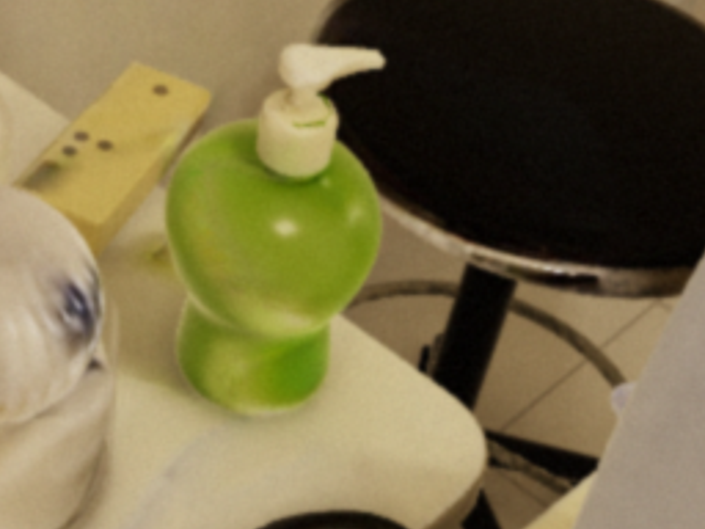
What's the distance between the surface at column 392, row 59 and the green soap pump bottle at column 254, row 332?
roughly 806 mm
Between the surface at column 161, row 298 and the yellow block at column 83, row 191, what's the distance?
roughly 55 mm
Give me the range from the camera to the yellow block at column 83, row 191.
roughly 818 mm
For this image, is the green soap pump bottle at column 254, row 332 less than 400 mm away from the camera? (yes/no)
no
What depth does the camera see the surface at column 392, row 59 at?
roughly 1518 mm
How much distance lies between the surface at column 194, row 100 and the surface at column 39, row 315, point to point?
roughly 245 mm
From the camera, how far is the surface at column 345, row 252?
roughly 724 mm
